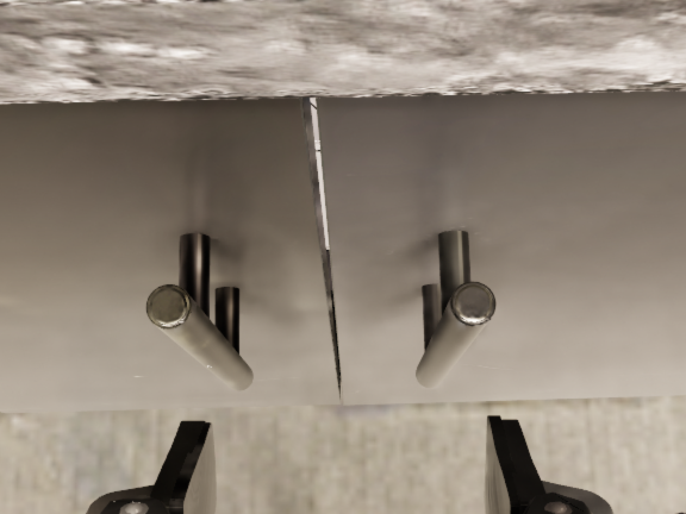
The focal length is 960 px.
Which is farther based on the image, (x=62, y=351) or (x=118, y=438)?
(x=118, y=438)

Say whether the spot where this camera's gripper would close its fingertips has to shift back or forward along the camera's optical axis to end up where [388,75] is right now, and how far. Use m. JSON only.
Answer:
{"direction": "back", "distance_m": 0.070}

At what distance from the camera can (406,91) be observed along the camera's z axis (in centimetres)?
15.3

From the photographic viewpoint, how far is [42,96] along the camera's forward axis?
6.03 inches

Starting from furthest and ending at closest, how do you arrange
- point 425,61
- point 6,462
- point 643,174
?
1. point 6,462
2. point 643,174
3. point 425,61

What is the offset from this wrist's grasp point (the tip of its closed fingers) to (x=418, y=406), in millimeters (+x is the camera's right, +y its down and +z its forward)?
(75, 107, 746)

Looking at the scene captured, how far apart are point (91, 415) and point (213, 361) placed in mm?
704

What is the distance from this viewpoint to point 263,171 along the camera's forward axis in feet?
0.761

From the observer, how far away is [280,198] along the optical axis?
253 mm

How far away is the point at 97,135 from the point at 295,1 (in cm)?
9.4

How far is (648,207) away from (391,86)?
0.461 ft

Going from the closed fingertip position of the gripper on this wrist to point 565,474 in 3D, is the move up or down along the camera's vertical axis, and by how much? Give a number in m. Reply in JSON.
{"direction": "down", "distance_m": 0.171}

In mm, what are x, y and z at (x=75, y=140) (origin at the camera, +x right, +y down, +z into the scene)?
(-58, -25, 209)

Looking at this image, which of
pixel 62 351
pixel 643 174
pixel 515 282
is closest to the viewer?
pixel 643 174

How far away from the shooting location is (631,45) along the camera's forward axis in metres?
0.139

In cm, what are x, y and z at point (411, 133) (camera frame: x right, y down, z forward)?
(1.5, -2.7, 20.7)

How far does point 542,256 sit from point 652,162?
9.5cm

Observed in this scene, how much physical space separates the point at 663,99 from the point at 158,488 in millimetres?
125

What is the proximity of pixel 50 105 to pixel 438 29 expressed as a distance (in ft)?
0.298

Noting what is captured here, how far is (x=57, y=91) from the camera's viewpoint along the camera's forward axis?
151 millimetres

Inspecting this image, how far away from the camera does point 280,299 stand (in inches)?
15.17

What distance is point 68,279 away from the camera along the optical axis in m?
0.340

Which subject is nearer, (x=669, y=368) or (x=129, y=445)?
(x=669, y=368)

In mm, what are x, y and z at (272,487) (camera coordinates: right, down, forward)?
(-70, 228, 946)

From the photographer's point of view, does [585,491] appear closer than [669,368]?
Yes

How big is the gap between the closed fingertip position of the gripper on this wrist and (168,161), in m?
0.078

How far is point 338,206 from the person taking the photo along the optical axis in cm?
25.8
